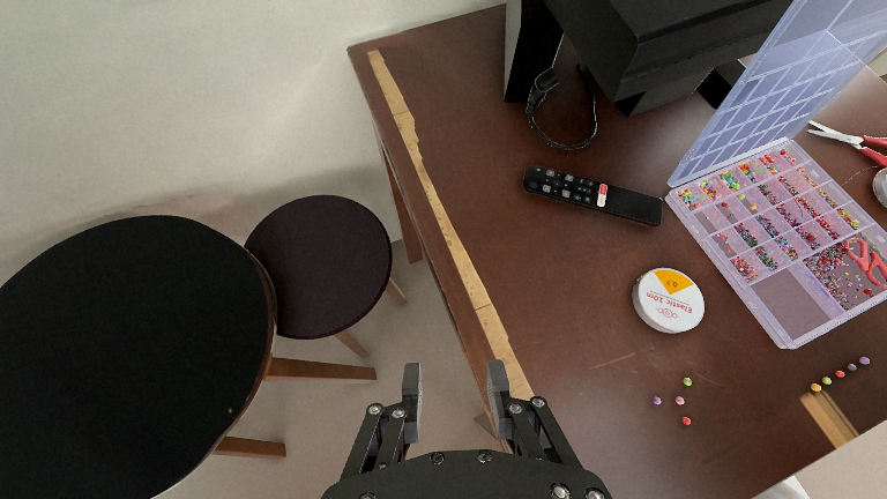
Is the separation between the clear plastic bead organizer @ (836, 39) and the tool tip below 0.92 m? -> yes
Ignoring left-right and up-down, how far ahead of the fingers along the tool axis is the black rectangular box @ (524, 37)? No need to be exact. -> about 30 cm
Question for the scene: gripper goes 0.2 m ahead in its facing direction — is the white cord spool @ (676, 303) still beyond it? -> no
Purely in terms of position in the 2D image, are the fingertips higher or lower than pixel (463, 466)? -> higher
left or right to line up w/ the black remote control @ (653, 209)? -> right
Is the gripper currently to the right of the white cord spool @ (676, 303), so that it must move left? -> no
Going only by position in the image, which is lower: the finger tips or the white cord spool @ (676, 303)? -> the finger tips
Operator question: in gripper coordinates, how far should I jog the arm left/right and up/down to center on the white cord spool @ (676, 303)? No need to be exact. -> right 24 cm, then down 5 cm
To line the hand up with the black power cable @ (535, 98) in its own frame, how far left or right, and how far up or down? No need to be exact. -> right 11 cm, then up 15 cm
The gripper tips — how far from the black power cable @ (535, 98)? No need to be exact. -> about 36 cm
